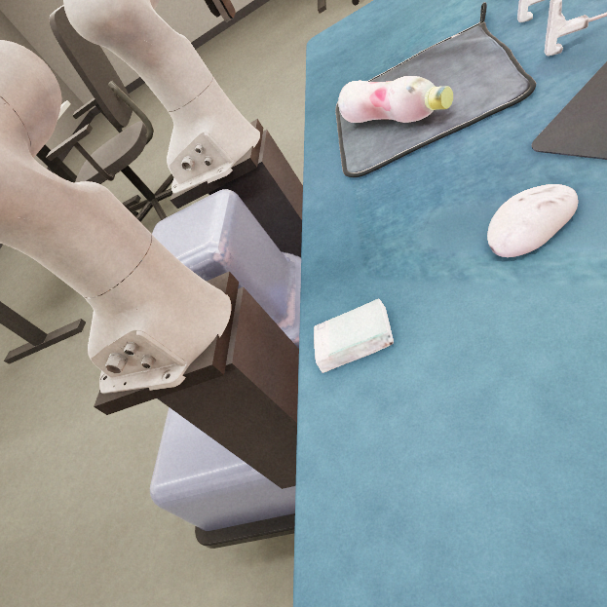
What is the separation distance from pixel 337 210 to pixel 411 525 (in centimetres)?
45.3

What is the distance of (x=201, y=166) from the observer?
0.976 meters

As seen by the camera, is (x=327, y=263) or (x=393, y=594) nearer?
(x=393, y=594)

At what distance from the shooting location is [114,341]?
593 mm

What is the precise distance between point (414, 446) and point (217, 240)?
0.498 metres

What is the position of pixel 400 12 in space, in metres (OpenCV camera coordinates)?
(0.220, -0.659, 1.086)

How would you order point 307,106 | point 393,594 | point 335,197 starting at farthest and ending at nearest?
1. point 307,106
2. point 335,197
3. point 393,594

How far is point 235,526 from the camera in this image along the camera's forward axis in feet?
3.655

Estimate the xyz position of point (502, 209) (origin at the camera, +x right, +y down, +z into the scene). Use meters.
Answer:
(0.204, -0.096, 0.492)

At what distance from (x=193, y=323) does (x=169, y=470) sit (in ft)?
1.922

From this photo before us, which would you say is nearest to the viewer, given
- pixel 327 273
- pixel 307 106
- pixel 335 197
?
pixel 327 273

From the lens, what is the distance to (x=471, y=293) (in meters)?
0.483

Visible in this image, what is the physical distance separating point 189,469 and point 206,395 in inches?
17.39

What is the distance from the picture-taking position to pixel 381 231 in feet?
2.033

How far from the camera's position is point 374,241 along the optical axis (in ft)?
2.015

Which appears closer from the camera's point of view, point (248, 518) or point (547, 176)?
point (547, 176)

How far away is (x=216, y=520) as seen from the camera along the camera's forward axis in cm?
109.6

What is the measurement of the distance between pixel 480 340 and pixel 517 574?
19.3cm

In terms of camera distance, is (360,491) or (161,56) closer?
(360,491)

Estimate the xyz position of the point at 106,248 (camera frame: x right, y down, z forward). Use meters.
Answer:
(-0.212, -0.059, 0.517)

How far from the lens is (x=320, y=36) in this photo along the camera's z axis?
1.275 meters

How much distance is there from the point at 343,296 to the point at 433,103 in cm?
32.1

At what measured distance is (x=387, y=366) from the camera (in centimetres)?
47.8
